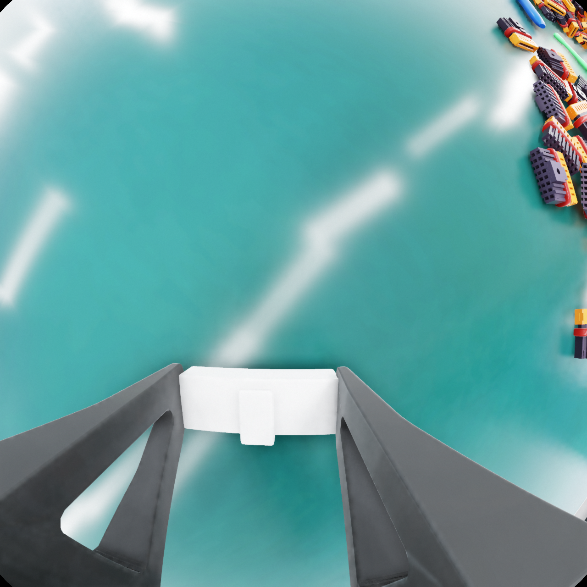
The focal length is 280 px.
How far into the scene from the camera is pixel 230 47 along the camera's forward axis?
3.96 inches

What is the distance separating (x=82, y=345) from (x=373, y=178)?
0.460ft

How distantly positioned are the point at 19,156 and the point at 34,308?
0.09 metres

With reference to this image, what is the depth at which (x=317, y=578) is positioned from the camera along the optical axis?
0.323 feet

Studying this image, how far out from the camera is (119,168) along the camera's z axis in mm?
97

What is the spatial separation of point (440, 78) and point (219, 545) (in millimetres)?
271

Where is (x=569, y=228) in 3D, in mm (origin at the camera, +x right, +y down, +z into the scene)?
(173, -41, 111)

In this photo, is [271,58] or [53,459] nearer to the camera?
[53,459]

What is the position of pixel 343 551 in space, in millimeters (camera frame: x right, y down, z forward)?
(26, 134, 100)

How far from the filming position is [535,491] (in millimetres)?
108

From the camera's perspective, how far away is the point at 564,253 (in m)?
0.11

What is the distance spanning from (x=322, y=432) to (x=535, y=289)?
0.13 meters

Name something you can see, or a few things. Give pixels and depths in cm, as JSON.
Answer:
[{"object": "loose connector", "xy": [549, 108], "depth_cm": 10.3}, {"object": "white housing", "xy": [265, 393], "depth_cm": 7.4}]

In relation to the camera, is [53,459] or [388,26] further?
[388,26]

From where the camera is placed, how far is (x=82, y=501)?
92 mm

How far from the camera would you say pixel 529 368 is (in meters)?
0.11

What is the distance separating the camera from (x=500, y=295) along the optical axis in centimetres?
10.6
